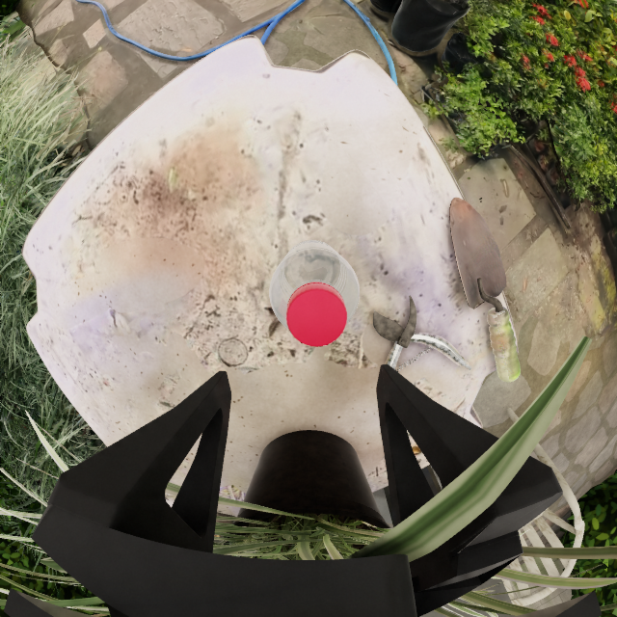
Query: Tell me if the clear water bottle at (293, 275) is farther away than the garden trowel at (480, 281).
Result: Nope
Query: quick q: the striped grass plant at (311, 490) farther from cam than point (496, 355)?
Result: Nope
Query: please estimate depth for point (259, 217)
(in m)
Result: 0.323
Query: Give me the range from the camera to the pruning shears at (382, 329). (in m)
Result: 0.353
